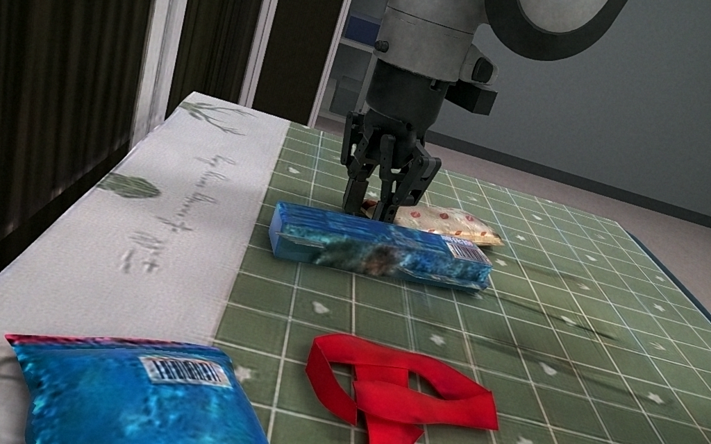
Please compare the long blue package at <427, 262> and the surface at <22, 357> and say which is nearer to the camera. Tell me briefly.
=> The closer one is the surface at <22, 357>.
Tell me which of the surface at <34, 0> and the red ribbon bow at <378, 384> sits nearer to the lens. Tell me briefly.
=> The red ribbon bow at <378, 384>, I think.
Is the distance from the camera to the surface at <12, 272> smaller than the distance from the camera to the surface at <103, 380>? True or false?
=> False.
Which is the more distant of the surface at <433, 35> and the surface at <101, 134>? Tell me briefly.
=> The surface at <101, 134>, it's more distant.
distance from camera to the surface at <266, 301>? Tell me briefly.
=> About 48 cm from the camera.
